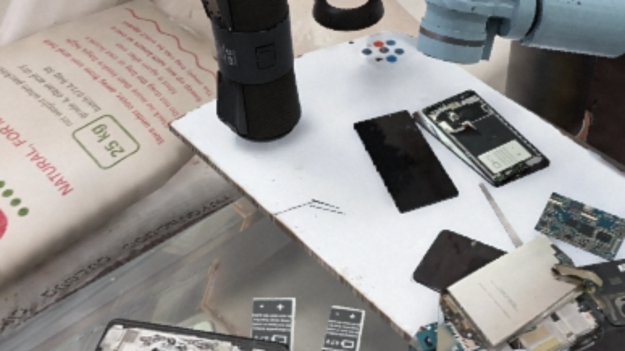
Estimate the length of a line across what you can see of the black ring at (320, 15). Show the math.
True span ~ 8.2 cm
Edge pixels: (312, 10), (384, 12)
Span in pixels = sqrt((384 - 312)**2 + (12 - 10)**2) = 72 px
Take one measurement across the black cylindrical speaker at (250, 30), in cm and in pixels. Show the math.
True span ~ 7.9 cm
Edge pixels: (213, 34), (290, 26)
Span in pixels = sqrt((290 - 213)**2 + (34 - 26)**2) = 77 px
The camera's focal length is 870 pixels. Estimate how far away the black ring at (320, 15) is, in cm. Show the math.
Distance = focal length * true span / span in pixels = 870 * 8.2 / 72 = 99.1 cm
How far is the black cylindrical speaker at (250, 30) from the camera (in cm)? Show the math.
Distance = focal length * true span / span in pixels = 870 * 7.9 / 77 = 89.3 cm
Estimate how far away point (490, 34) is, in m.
0.827
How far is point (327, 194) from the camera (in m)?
0.948
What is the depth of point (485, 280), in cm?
84.5
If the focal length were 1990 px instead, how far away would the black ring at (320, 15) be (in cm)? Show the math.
Distance = focal length * true span / span in pixels = 1990 * 8.2 / 72 = 226.6 cm
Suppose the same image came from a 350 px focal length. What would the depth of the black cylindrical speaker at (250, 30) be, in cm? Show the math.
Distance = focal length * true span / span in pixels = 350 * 7.9 / 77 = 35.9 cm
